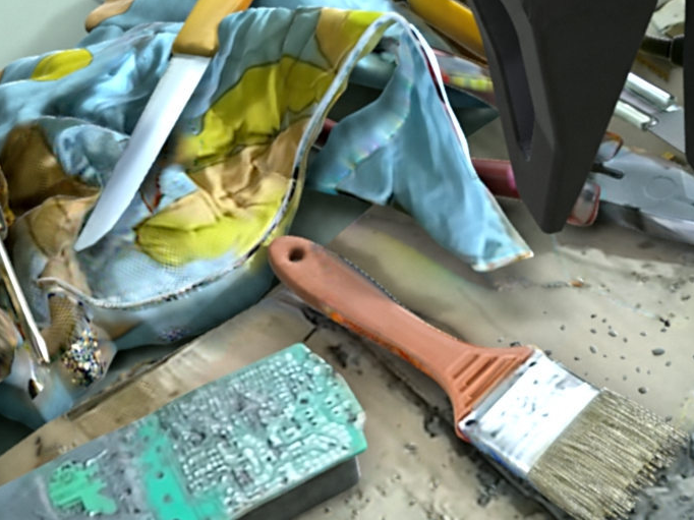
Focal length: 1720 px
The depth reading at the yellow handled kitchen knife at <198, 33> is 0.631 m.
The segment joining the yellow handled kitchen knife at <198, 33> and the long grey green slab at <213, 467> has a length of 0.182 m.
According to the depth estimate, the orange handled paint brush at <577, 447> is 0.524 m from the camera.
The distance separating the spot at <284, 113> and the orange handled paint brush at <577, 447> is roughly 0.163 m.
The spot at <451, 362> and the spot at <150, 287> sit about 0.105 m from each other.
